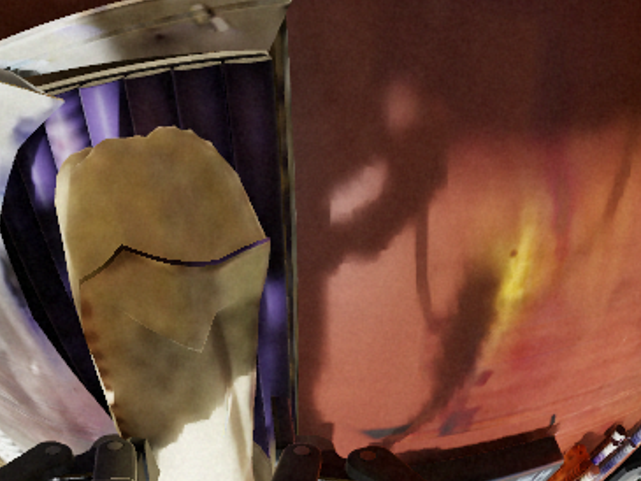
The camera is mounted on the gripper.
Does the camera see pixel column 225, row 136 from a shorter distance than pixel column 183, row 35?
nope

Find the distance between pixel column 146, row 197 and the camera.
2.8 in

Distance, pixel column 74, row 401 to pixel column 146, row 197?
4.4 in

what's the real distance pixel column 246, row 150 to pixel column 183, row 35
1.6 in

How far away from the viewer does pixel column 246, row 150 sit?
4.6 in

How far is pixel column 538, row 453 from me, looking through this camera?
11.7 in

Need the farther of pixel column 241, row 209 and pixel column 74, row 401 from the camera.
pixel column 74, row 401

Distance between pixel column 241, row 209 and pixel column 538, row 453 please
14.1 in

